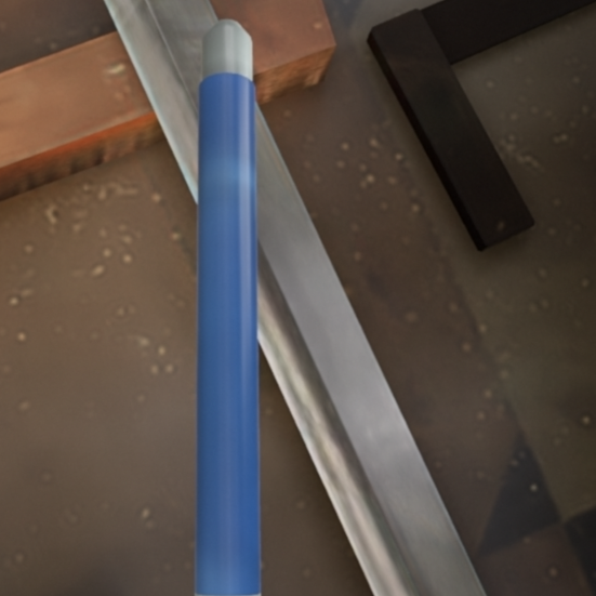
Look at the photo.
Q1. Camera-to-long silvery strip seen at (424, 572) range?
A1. 29.2 cm

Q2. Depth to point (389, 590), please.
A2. 29.6 cm

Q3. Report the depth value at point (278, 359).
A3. 31.0 cm

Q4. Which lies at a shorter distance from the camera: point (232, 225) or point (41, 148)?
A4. Point (232, 225)

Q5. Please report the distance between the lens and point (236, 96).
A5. 12.7 cm

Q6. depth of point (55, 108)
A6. 32.3 cm

